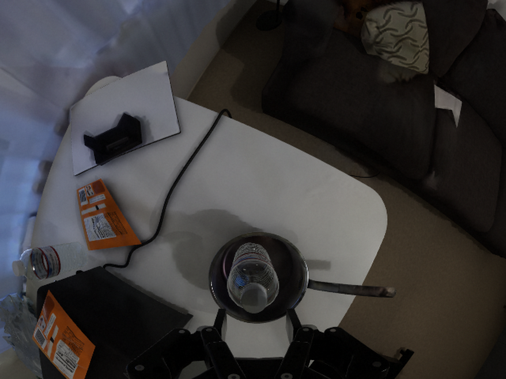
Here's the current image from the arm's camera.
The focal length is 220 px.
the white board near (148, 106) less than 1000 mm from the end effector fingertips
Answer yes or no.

Yes.

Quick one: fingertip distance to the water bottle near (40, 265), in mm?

Around 387 mm.

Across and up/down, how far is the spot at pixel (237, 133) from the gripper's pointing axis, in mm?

Left: 33 mm, then up: 245 mm.

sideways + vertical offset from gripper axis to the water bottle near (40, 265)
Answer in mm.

Left: 380 mm, then down: 13 mm.

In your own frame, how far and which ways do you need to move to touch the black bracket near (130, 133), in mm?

Left: 250 mm, then up: 247 mm, then forward: 195 mm.

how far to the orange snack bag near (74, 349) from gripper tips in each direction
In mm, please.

Left: 245 mm, then down: 101 mm, then forward: 8 mm.

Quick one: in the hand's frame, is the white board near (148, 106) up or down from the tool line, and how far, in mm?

Up: 314 mm.

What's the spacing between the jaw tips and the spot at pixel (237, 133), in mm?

Around 332 mm.

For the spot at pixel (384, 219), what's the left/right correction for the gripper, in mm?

Right: 272 mm.

